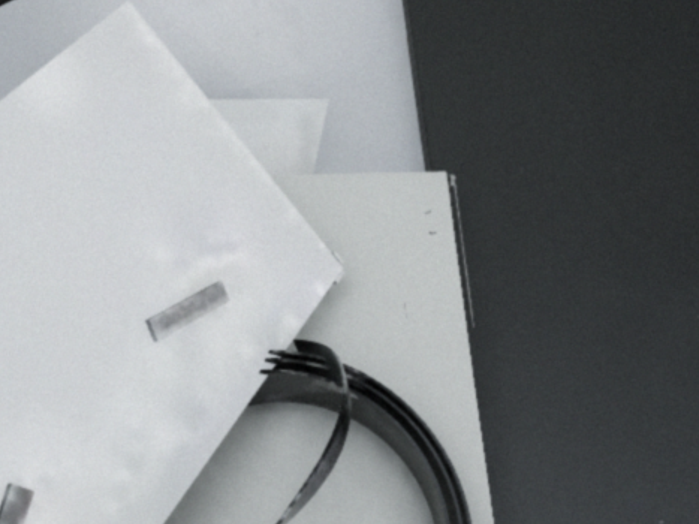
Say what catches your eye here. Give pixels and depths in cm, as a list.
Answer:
- black ring (389, 421): 62.7 cm

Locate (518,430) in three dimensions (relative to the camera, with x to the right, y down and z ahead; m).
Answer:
(0.121, 0.121, 0.765)

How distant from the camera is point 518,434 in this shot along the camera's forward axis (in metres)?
0.764

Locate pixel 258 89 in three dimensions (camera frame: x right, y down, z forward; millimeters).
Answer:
(-80, -151, 917)

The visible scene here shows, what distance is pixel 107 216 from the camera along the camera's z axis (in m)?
0.556

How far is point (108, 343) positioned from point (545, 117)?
0.489 m

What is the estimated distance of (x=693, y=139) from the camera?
904 mm

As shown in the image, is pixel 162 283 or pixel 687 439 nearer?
pixel 162 283

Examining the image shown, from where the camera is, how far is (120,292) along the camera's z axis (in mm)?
555

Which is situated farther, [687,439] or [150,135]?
[687,439]

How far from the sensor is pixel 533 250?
33.00 inches

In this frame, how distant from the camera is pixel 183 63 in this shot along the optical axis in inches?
36.37

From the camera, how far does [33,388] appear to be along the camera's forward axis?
0.510 metres

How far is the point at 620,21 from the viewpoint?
0.960 metres

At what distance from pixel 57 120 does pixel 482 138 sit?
1.421 ft

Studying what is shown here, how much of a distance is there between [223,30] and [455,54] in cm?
20.9

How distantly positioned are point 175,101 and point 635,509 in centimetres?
42.3

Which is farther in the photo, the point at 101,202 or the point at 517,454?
the point at 517,454
